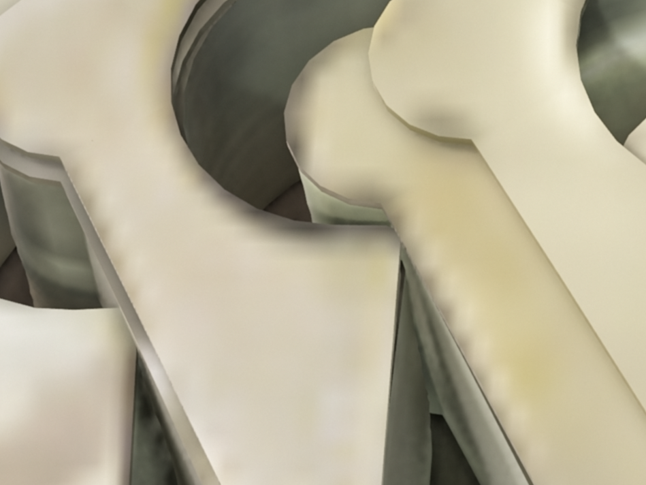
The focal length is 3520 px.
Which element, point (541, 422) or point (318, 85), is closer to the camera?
point (541, 422)

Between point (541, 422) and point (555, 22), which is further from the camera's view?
point (555, 22)

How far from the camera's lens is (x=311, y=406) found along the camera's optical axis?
59.9cm

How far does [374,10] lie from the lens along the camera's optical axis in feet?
2.174

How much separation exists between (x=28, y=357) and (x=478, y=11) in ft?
0.334

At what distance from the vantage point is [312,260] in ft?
2.012

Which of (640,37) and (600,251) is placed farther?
(640,37)

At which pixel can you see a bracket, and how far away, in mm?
(75, 71), 639 mm

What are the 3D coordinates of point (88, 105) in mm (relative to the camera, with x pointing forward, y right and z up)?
(635, -42, 25)

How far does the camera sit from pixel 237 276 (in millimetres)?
613

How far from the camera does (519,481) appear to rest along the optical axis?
23.66 inches

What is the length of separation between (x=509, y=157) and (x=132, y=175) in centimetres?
6.8

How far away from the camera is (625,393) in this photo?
59.1 centimetres

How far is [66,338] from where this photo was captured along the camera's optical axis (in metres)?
0.631

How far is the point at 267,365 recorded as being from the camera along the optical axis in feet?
1.981

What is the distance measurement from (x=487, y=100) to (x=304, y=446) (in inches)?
2.86

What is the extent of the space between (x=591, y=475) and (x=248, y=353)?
64 mm

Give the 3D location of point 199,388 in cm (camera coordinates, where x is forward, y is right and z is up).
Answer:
(60.3, -2.1, -2.5)
